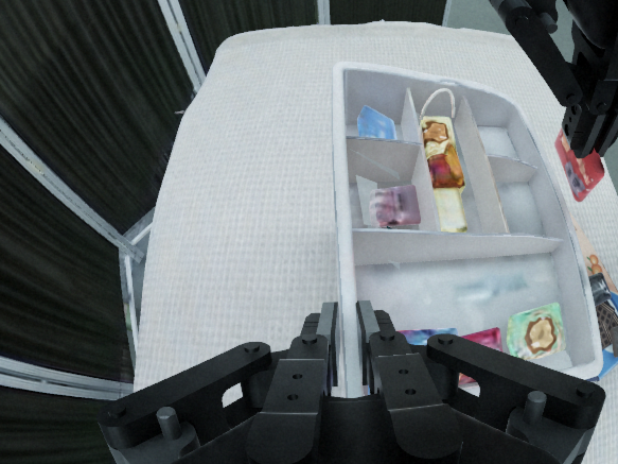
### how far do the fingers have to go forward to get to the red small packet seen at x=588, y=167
0.5 inches

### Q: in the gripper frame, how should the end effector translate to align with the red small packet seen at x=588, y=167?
right by 5.1 inches and up by 2.9 inches

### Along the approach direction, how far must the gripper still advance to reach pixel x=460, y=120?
4.6 inches

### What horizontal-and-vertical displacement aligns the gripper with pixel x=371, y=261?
right by 0.6 inches and up by 0.6 inches

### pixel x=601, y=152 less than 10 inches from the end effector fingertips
yes

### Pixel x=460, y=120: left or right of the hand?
right

